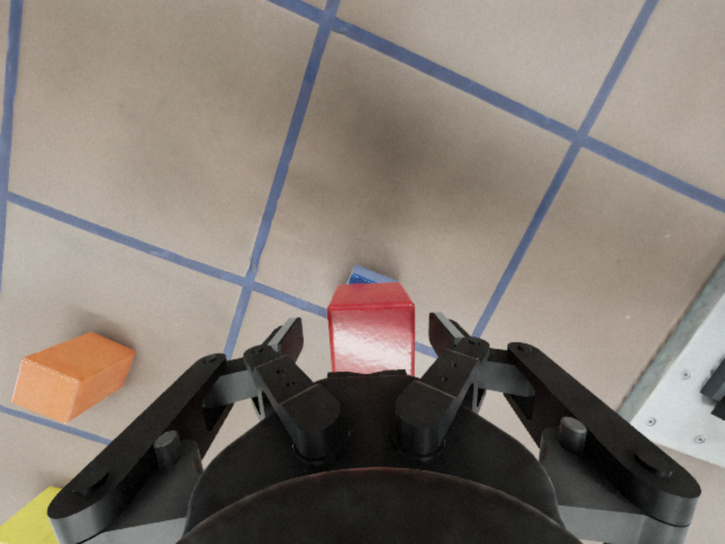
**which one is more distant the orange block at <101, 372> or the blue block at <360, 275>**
The orange block

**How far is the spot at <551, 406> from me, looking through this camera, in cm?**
Around 7.0 centimetres

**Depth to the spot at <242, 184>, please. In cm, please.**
Around 20.3 centimetres

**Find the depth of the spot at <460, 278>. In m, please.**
Around 0.219 metres

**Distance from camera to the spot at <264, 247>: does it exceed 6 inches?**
Yep

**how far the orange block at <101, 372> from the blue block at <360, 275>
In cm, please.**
Around 26.0 centimetres

